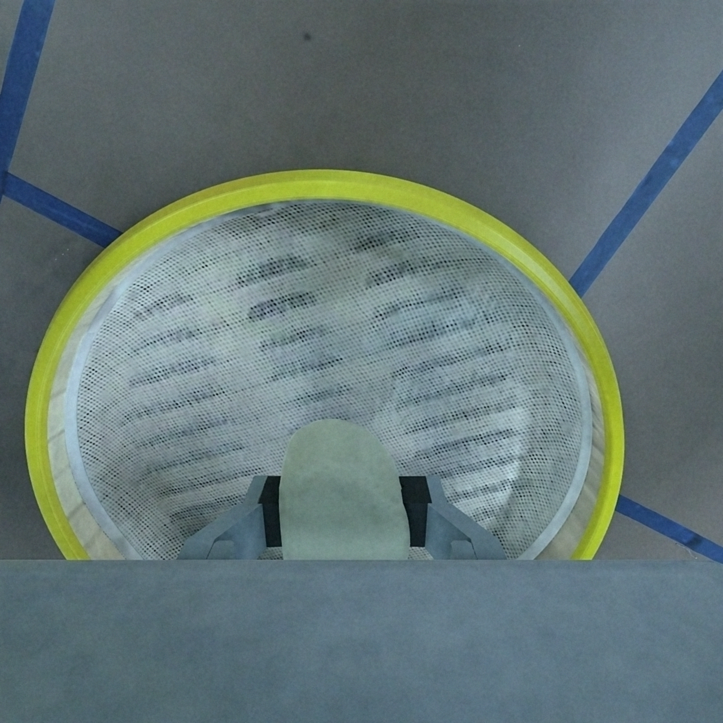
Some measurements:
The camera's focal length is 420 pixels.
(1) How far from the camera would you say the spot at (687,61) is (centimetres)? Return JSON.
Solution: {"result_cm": 16.7}
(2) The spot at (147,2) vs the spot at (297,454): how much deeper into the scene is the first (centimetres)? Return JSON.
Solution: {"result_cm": 3.1}
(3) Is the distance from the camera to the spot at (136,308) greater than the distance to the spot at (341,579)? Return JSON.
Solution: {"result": true}
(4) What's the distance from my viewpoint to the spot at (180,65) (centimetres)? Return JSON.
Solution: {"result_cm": 16.6}
